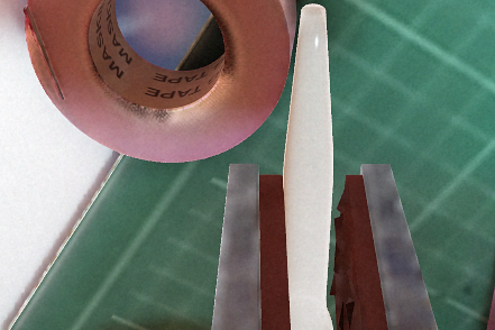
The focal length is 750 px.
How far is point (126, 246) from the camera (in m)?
0.17
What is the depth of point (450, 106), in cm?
14.9
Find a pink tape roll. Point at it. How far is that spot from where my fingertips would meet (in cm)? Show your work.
Where the fingertips would meet: at (306, 229), depth ~ 9.9 cm
Pink tape roll: at (161, 127), depth ~ 13.3 cm
Ahead = object depth - fingertip depth = 13.3 - 9.9 = 3.4 cm
Right of the fingertips ~ -2.3 cm
Down from the fingertips ~ -1.4 cm
Straight-line distance = sqrt(ahead**2 + right**2 + down**2) = sqrt(3.4**2 + (-2.3)**2 + (-1.4)**2) = 4.3 cm
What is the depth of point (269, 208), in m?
0.09
